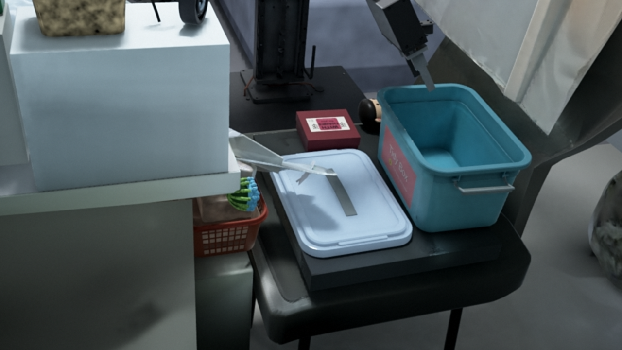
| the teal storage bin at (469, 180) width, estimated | 11 in. |
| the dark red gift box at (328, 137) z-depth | 48 in. |
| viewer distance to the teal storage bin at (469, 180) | 40 in. |
